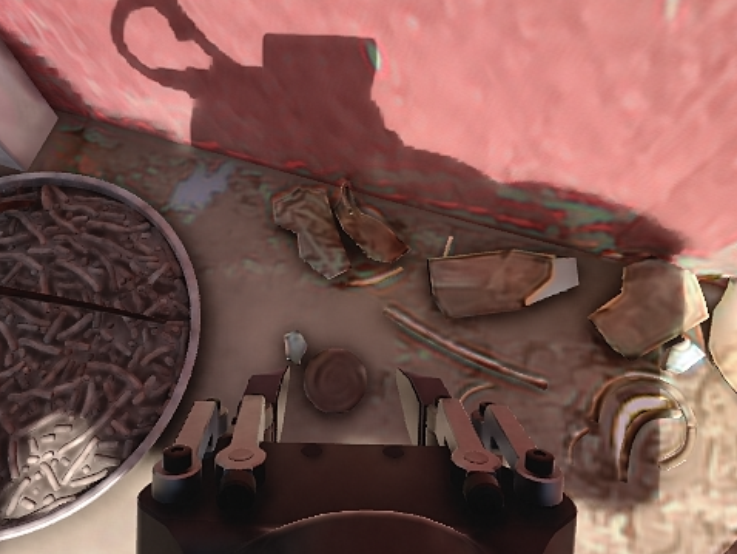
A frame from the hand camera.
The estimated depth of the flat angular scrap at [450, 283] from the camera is 262 millimetres.
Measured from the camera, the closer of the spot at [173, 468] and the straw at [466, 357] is the spot at [173, 468].
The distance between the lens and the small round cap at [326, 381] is 245 millimetres.
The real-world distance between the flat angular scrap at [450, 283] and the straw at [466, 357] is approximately 35 millimetres.
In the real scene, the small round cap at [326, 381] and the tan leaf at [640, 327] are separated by 148 millimetres, point to point.
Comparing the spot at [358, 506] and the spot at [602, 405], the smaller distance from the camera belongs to the spot at [358, 506].
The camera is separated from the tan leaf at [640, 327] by 258 millimetres.
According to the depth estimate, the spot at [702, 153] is 197 millimetres from the camera.
